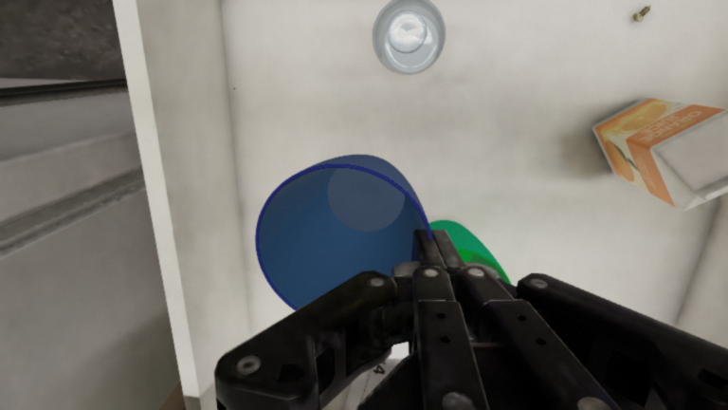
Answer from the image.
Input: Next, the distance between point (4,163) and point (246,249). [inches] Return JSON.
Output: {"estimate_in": 6.8}
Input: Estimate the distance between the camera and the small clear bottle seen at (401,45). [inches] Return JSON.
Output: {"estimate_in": 6.4}
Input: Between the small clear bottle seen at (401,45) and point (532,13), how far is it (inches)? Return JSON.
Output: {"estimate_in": 5.7}
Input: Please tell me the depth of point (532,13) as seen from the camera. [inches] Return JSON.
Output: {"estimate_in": 10.1}
